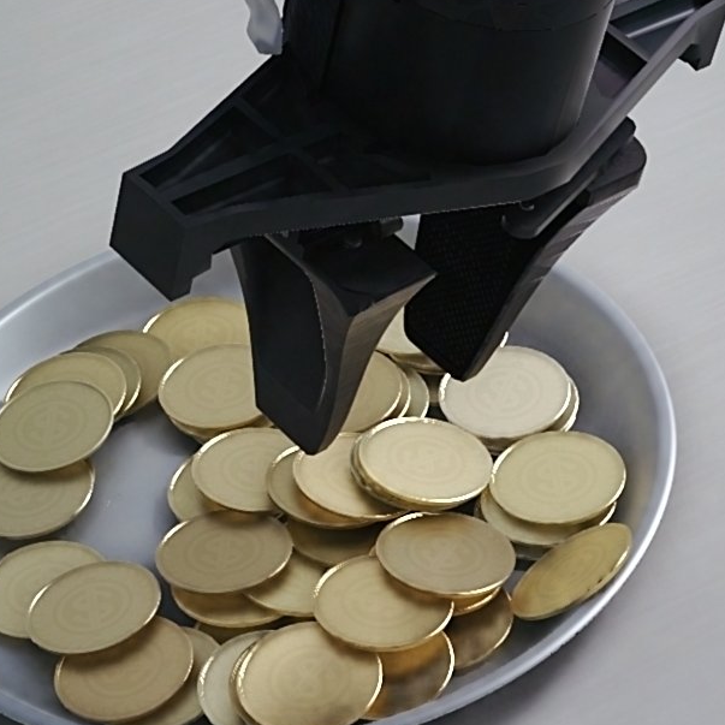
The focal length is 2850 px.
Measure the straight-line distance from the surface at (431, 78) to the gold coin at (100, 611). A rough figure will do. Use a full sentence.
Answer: The real-world distance between the surface at (431, 78) and the gold coin at (100, 611) is approximately 18 centimetres.
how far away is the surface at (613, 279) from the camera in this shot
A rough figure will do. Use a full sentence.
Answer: Looking through the camera, the surface at (613, 279) is about 77 centimetres away.
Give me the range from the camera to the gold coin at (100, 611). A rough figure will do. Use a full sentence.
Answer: From the look of it, the gold coin at (100, 611) is 69 centimetres from the camera.
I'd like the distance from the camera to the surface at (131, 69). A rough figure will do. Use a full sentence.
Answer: The distance between the lens and the surface at (131, 69) is 88 centimetres.
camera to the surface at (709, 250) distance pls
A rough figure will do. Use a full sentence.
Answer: Along the camera's viewing axis, the surface at (709, 250) is 78 centimetres out.
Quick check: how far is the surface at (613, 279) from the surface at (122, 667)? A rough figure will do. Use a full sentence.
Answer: The surface at (613, 279) and the surface at (122, 667) sit about 19 centimetres from each other.
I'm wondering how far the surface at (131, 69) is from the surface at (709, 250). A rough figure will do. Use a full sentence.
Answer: From the surface at (709, 250) to the surface at (131, 69) it is 20 centimetres.
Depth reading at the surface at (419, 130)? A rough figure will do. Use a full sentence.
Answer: Measured from the camera, the surface at (419, 130) is 58 centimetres away.
